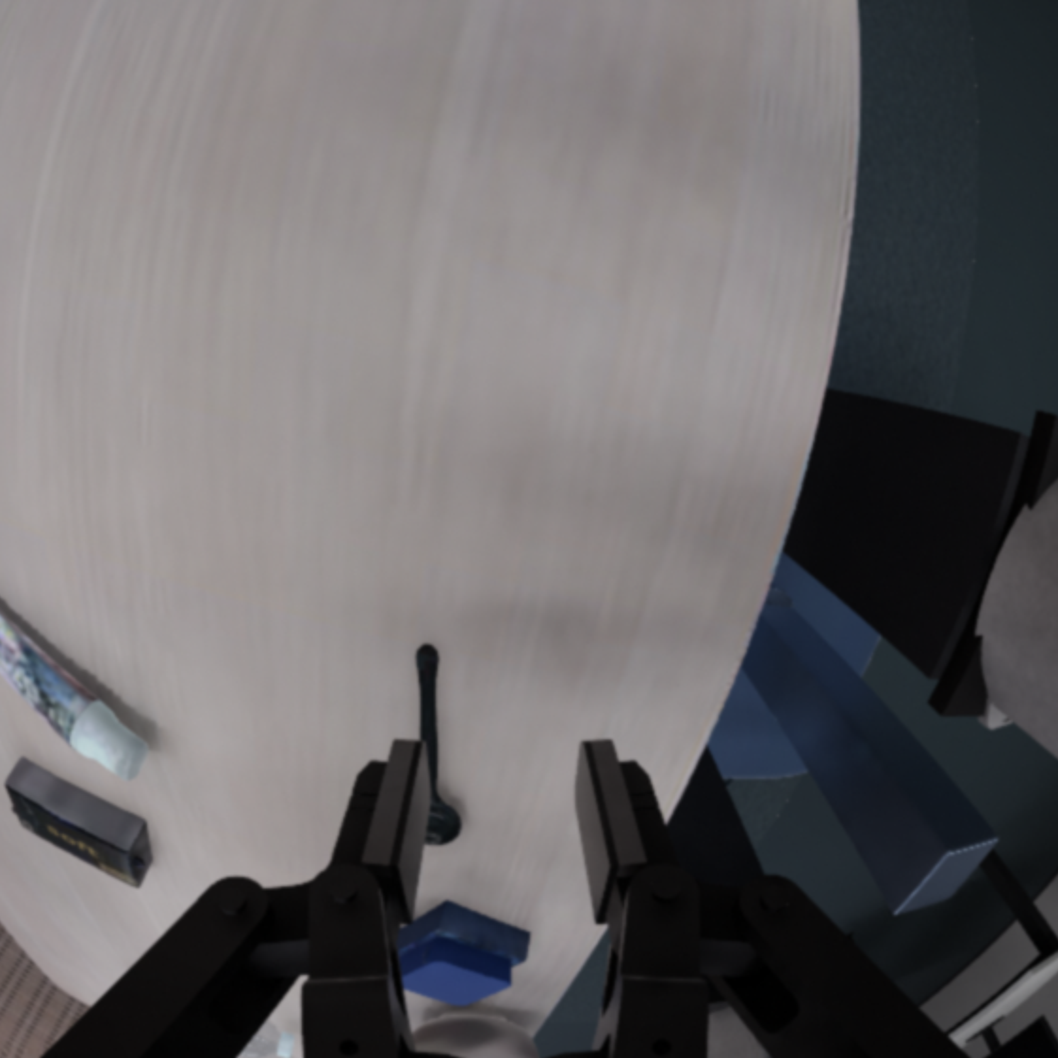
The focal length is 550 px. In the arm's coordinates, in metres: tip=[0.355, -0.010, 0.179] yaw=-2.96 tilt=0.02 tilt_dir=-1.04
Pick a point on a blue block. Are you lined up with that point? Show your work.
Blue block: pixel (451, 966)
Where the gripper would land: (503, 597)
Error right in the image: about -0.028 m
Error up in the image: about -0.218 m
Image right, in the arm's axes = (cos(yaw), sin(yaw)) = (cos(-2.96), sin(-2.96)) = (-0.984, -0.181)
Image up, in the arm's axes = (-sin(yaw), cos(yaw)) = (0.181, -0.984)
Move = error right * image right + error up * image up = -0.028 * (-0.984, -0.181) + (-0.218) * (0.181, -0.984) = (-0.012, 0.220) m
Goal = tip + move = (0.355, -0.010) + (-0.012, 0.220) = (0.343, 0.210) m
Distance to move = sqrt((-0.012)^2 + 0.220^2) = 0.220 m
Lined up (within 0.02 m)? 0.220 >= 0.02, so no
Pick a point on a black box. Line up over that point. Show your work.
Black box: pixel (100, 847)
Where the gripper would land: (503, 597)
Error right in the image: about -0.254 m
Error up in the image: about -0.181 m
Image right, in the arm's axes = (cos(yaw), sin(yaw)) = (cos(-2.96), sin(-2.96)) = (-0.984, -0.181)
Image up, in the arm's axes = (-sin(yaw), cos(yaw)) = (0.181, -0.984)
Move = error right * image right + error up * image up = -0.254 * (-0.984, -0.181) + (-0.181) * (0.181, -0.984) = (0.217, 0.224) m
Goal = tip + move = (0.355, -0.010) + (0.217, 0.224) = (0.572, 0.214) m
Distance to move = sqrt(0.217^2 + 0.224^2) = 0.312 m
Lined up already (within 0.02 m)? 0.312 >= 0.02, so no
